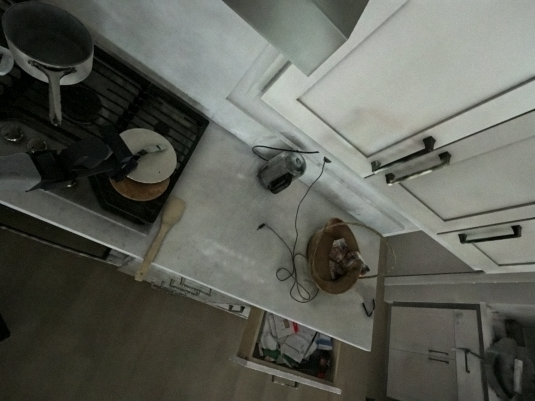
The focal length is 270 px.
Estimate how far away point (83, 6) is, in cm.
87.5
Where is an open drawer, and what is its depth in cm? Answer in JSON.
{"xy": [252, 321], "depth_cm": 118.5}
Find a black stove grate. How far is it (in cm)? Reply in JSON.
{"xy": [22, 86], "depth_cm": 78.5}
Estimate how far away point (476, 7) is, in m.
0.377
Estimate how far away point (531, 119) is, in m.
0.480
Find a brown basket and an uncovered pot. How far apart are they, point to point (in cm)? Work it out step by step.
Brown basket: pixel (348, 279), depth: about 124.3 cm
Uncovered pot: pixel (57, 58), depth: about 83.9 cm
Difference in the image plane: about 129.6 cm
Depth difference = 124.3 - 83.9 = 40.4 cm
Total distance = sqrt(difference in the image plane^2 + depth difference^2) = sqrt(129.6^2 + 40.4^2) = 135.8 cm
